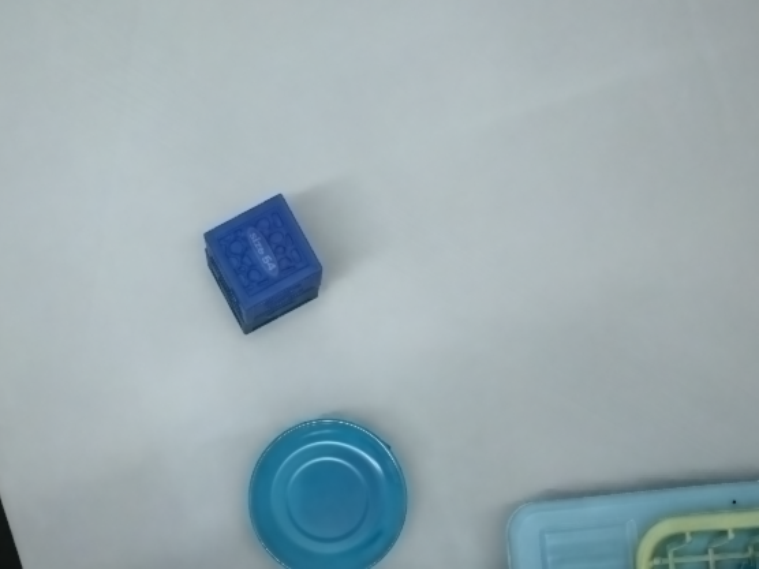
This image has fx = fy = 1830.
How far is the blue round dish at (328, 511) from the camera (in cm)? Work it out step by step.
Actual size ≈ 9.7 cm
Edge pixels: (248, 493), (406, 493)
Size in pixels = 406 - 248 = 158 px
Distance from the camera = focal length * actual size / size in pixels = 1830 * 9.7 / 158 = 112.3 cm
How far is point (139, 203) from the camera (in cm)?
120.8
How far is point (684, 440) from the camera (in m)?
1.185
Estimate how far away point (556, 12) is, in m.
1.241
